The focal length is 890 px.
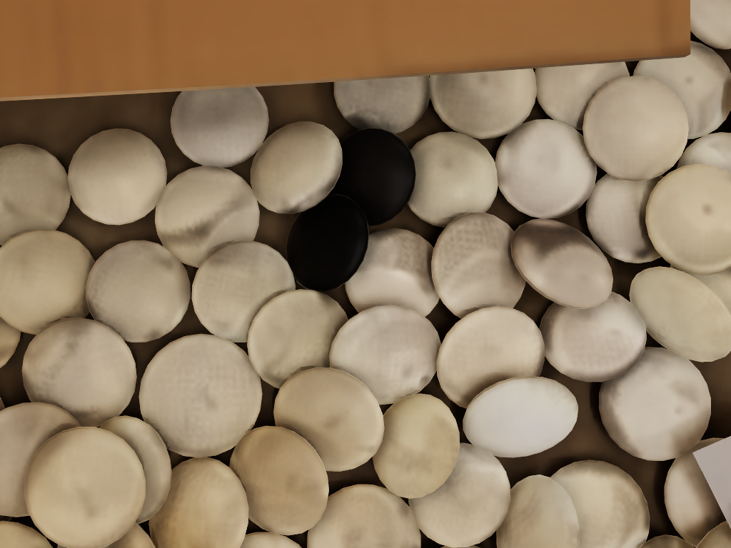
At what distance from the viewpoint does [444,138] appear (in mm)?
366

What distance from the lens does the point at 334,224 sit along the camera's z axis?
35.0cm

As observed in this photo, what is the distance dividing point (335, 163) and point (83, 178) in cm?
10.3

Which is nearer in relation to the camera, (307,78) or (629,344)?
(307,78)

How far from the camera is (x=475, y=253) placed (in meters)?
0.349

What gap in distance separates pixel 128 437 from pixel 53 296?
0.207ft

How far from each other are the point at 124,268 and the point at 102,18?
0.497 feet

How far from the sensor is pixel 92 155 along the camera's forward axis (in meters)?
0.361

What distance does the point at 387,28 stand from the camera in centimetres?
22.1

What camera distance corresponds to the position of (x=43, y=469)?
1.064ft

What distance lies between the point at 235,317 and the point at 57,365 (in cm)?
7.1

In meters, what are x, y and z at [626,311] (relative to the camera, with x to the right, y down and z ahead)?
(0.104, 0.015, 0.354)

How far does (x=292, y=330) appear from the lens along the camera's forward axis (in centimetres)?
34.5

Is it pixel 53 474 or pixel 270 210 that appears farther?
pixel 270 210

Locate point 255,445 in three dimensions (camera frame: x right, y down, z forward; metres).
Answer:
(-0.042, 0.066, 0.342)

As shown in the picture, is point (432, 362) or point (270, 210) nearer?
point (432, 362)

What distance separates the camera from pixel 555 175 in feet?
1.182
